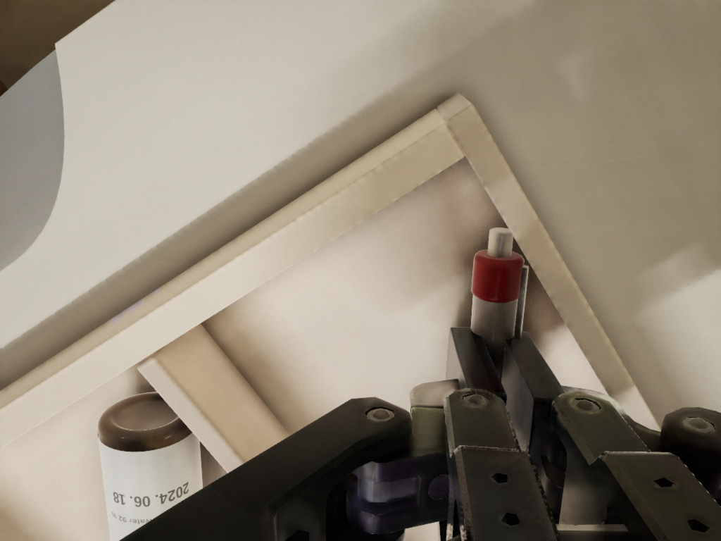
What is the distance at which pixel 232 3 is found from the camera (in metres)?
0.151

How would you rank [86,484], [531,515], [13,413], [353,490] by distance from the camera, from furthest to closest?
[86,484]
[13,413]
[353,490]
[531,515]

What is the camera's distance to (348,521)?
12.5 centimetres

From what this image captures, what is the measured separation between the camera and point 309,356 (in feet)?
0.575

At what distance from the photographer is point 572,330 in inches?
5.73

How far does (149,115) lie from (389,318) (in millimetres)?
77

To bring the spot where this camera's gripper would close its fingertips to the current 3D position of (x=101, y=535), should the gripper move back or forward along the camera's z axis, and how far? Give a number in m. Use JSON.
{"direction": "forward", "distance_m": 0.022}

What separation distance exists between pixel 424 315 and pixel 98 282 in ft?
0.275

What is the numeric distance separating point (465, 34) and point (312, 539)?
113mm

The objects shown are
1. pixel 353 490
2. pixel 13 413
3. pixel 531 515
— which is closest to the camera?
pixel 531 515

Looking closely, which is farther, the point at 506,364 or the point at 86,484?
the point at 86,484

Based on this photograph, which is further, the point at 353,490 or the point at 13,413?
the point at 13,413

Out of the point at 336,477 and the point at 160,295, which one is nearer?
the point at 336,477

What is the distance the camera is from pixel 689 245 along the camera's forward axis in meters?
0.169

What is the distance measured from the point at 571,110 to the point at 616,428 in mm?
79

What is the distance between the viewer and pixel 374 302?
17.1cm

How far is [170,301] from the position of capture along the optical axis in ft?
0.468

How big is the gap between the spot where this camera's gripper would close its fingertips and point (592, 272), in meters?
0.037

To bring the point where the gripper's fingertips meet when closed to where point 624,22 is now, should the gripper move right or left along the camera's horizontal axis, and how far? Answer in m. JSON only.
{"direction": "right", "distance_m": 0.029}

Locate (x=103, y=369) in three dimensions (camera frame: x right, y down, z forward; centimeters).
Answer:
(-5.7, 2.2, 14.8)

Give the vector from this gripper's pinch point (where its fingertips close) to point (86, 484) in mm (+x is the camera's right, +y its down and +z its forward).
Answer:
(-108, 36, 17)

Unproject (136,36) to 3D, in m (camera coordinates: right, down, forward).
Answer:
(-0.051, -0.053, 0.153)

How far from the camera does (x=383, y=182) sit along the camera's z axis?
0.444 feet

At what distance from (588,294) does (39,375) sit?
0.138m

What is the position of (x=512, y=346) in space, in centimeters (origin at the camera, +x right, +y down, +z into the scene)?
(3.6, 1.8, 15.6)

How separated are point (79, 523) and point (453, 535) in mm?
134

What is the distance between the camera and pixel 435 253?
0.167 meters
